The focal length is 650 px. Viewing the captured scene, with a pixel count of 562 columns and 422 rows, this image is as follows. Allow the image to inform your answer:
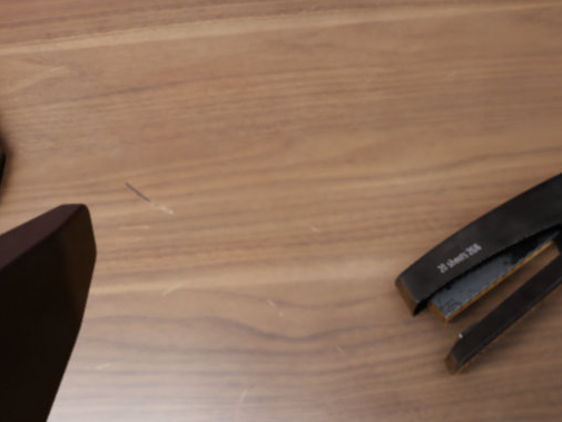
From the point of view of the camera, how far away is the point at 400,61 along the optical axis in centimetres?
43.0

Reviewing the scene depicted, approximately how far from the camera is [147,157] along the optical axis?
41.9cm

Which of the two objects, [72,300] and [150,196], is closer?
[72,300]

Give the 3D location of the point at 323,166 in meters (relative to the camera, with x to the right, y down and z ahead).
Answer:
(0.027, -0.028, 0.410)

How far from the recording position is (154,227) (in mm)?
404

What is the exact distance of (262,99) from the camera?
42.8 cm

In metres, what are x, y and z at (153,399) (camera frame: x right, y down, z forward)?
(-0.073, 0.108, 0.370)

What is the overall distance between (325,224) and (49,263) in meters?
0.312

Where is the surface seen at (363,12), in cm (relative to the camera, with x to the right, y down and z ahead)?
(5.6, -13.5, 44.4)

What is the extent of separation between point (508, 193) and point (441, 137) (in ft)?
0.174

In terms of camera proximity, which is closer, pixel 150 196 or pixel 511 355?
pixel 511 355

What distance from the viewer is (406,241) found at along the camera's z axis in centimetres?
39.1

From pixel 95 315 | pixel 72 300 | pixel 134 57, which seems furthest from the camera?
pixel 134 57

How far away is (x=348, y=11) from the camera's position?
1.460 ft

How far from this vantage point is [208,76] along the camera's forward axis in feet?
1.429

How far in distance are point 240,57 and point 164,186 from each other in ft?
0.339

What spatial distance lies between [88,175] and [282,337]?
0.535ft

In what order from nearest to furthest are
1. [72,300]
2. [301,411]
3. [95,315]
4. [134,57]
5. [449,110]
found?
1. [72,300]
2. [301,411]
3. [95,315]
4. [449,110]
5. [134,57]

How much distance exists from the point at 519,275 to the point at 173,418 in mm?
215

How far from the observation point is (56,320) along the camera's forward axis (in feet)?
0.308

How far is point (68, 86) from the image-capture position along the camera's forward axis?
0.440 m

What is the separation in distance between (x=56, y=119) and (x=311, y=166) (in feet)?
0.571
